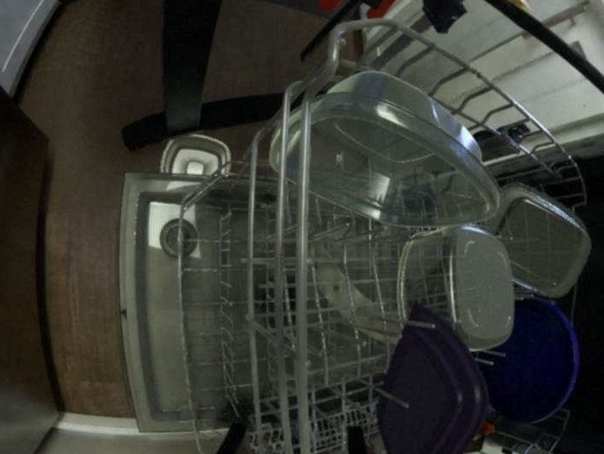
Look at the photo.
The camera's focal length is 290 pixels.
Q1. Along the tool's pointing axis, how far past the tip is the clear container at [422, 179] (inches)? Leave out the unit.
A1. 6.4

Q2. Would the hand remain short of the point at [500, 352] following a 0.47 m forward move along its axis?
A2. no

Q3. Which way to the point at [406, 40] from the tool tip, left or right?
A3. right

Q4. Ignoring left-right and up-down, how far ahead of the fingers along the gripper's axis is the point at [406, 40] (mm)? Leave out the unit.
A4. 185

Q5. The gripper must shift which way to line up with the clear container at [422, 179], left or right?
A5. right

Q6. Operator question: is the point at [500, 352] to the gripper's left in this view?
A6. no

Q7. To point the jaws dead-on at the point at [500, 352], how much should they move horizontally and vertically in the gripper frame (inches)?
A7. 11.3 right, then 2.7 down

